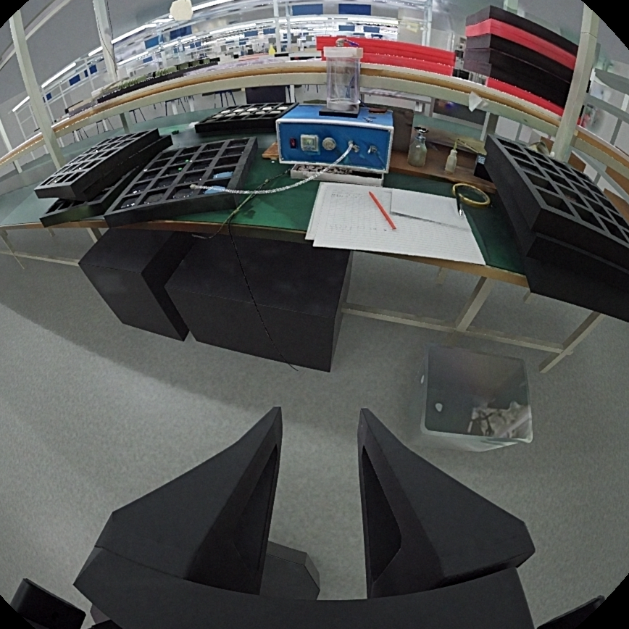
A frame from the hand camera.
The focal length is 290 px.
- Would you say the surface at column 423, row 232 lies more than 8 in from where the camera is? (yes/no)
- Yes.
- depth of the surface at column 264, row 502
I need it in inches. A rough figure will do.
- It's 3 in away.
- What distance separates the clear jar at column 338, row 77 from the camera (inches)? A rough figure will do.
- Approximately 17 in.
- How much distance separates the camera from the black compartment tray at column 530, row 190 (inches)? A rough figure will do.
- 12 in.
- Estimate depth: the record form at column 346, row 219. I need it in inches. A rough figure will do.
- About 19 in from the camera.
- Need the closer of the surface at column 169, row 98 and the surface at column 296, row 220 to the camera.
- The surface at column 296, row 220 is the nearer one.
